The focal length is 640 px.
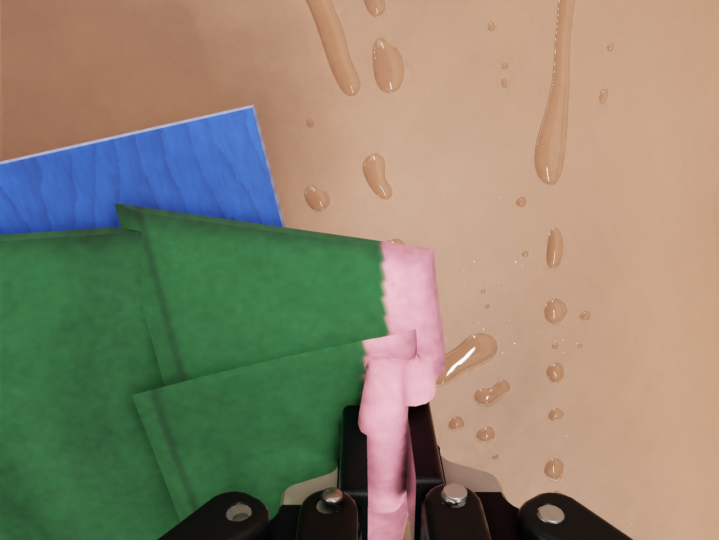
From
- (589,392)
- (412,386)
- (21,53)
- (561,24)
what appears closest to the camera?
(412,386)

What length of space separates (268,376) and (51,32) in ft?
0.558

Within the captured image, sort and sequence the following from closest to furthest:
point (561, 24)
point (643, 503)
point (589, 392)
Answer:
point (561, 24) → point (589, 392) → point (643, 503)

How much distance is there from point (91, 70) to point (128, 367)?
0.456ft

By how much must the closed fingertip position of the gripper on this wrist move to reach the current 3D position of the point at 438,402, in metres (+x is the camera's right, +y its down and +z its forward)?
(0.032, 0.021, 0.136)

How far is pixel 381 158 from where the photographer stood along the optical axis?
0.275 m

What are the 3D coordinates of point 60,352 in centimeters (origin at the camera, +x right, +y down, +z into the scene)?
(-7.8, 2.2, 16.7)

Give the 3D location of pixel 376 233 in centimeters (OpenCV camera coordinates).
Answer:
(0.7, -1.6, 28.5)

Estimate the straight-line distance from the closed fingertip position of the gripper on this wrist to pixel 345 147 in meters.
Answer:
0.136

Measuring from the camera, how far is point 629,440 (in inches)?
13.14

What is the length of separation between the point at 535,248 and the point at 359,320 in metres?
0.152

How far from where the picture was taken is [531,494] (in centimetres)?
33.6

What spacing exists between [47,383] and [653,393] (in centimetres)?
28.2

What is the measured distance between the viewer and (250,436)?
17.3 cm

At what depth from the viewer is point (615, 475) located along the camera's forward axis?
13.36 inches

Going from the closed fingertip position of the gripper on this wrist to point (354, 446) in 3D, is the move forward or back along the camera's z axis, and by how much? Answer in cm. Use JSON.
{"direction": "back", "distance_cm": 2.3}

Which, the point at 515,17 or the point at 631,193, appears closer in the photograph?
the point at 515,17

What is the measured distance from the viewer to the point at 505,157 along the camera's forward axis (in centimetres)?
28.3

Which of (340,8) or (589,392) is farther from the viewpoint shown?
(589,392)

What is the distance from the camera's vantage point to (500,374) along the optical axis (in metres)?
0.313

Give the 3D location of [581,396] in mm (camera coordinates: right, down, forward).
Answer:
(111, 63, 323)

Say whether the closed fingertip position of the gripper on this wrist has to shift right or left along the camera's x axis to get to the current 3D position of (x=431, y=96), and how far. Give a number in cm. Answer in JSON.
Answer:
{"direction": "right", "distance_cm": 2.4}

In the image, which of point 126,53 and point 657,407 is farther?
point 657,407

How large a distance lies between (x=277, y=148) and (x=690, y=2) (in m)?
0.186

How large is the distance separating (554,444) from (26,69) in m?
0.294

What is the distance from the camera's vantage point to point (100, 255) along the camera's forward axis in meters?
0.162

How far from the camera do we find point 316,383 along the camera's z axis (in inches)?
6.71
